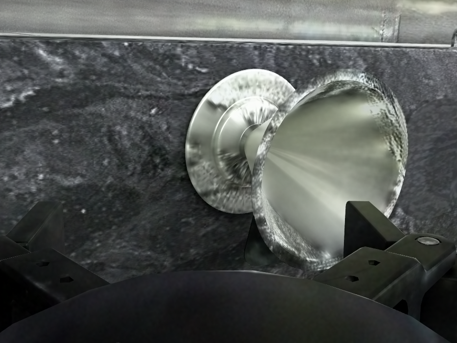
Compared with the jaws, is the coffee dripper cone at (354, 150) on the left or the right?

right

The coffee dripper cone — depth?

337 mm

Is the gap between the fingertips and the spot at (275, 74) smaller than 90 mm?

no

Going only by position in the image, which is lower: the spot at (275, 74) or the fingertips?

the fingertips

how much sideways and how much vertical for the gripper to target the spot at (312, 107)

62 mm right, 19 mm up

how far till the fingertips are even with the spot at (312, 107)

142 mm

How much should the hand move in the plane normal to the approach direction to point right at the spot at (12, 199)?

102 mm left, 26 mm down

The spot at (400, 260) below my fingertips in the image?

yes

